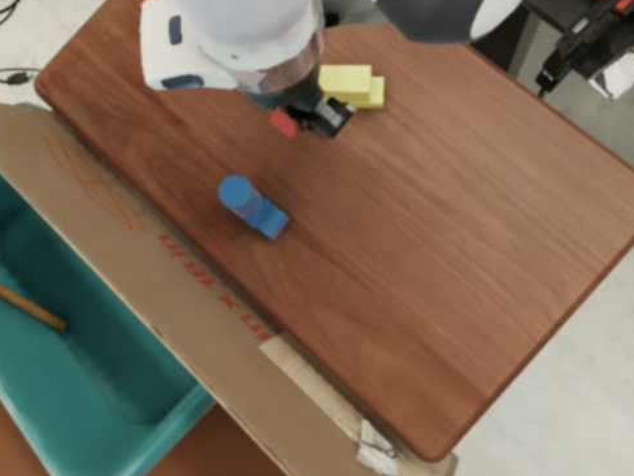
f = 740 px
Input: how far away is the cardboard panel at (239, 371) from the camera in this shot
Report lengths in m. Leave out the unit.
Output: 0.657
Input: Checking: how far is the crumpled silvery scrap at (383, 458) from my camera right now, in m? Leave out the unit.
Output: 0.703
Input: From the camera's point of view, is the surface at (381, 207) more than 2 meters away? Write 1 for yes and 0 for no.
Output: 0
